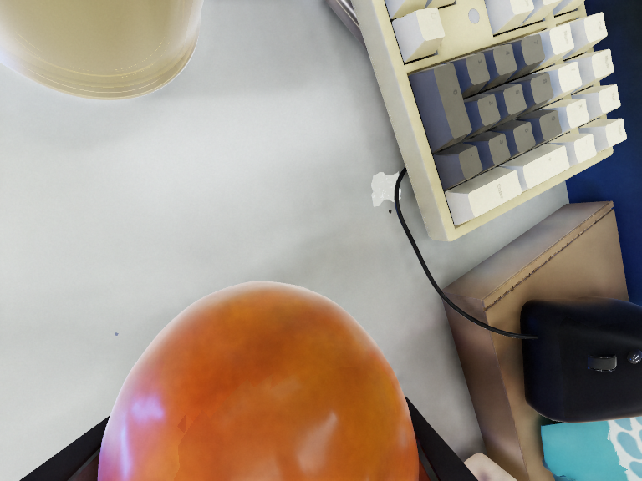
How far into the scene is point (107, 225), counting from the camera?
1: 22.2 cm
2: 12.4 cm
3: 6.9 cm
2

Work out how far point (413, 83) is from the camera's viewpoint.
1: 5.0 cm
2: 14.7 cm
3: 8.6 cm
2

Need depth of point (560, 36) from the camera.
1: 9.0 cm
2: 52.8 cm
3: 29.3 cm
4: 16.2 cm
4

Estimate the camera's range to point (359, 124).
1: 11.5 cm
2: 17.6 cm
2

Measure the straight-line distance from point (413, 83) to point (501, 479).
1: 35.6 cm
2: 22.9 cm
2

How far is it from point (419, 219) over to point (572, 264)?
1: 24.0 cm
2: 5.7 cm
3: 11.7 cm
3

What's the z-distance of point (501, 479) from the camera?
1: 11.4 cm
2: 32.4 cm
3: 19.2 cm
3

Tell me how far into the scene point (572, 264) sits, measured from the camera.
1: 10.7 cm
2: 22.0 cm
2

